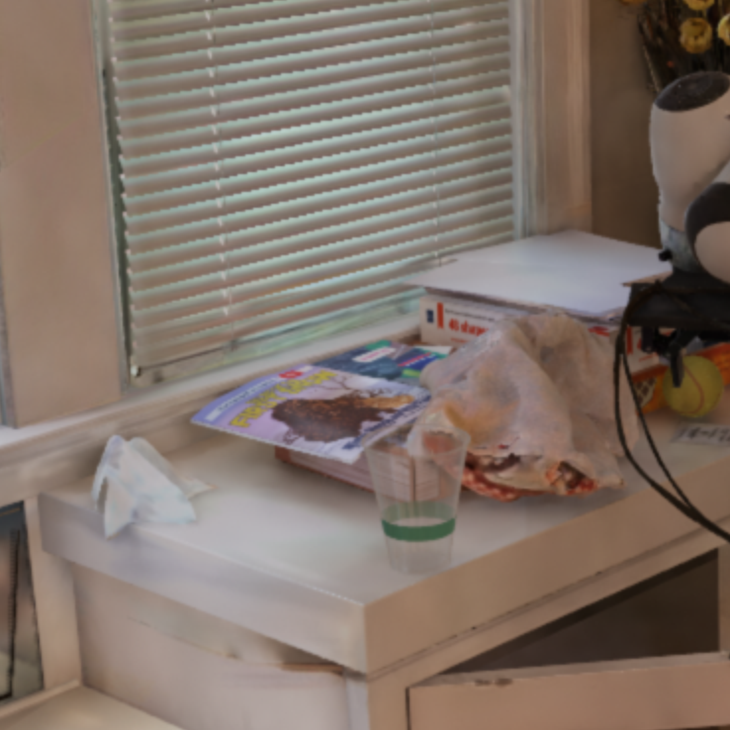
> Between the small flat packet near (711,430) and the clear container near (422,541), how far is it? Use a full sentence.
The clear container near (422,541) and the small flat packet near (711,430) sit about 0.47 meters from each other.
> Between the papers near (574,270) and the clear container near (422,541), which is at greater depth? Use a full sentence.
Comparing how far the papers near (574,270) and the clear container near (422,541) are from the camera, the farther is the papers.
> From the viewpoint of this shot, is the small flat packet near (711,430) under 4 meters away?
yes
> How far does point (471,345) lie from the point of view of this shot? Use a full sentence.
The camera sees point (471,345) at a depth of 2.01 meters.
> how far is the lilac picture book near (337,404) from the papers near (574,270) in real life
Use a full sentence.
Going straight from the papers near (574,270) to the lilac picture book near (337,404) covers 0.39 meters.
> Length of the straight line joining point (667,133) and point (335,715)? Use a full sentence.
The distance from point (667,133) to point (335,715) is 0.59 meters.
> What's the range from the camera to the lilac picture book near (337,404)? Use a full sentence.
The camera's distance to the lilac picture book near (337,404) comes out to 2.07 meters.
